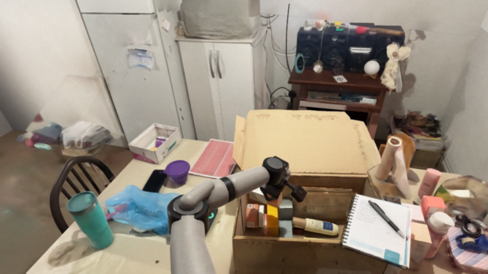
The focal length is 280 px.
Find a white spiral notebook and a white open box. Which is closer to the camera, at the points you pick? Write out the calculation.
White spiral notebook: at (361, 224), depth ≈ 84.3 cm
White open box: at (147, 136), depth ≈ 165.3 cm
Compare the depths: 84.3 < 165.3
Closer: white spiral notebook
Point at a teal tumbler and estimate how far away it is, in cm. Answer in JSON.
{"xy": [95, 219], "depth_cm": 102.0}
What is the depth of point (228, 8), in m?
2.117
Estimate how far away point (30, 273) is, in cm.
103.9
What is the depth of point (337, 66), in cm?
216.8
